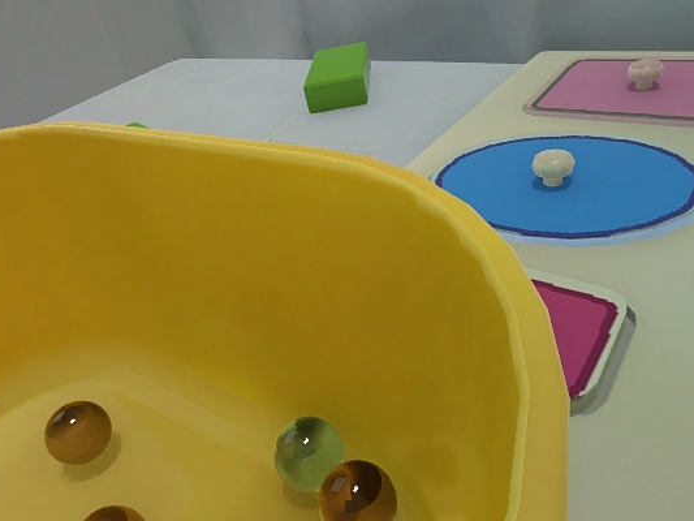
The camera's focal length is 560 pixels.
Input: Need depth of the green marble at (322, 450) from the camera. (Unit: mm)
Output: 97 millimetres
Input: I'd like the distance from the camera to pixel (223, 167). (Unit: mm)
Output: 92 millimetres
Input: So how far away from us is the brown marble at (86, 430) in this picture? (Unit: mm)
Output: 113 millimetres
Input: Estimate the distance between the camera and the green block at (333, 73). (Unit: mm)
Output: 269 millimetres
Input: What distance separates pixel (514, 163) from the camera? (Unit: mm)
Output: 178 millimetres
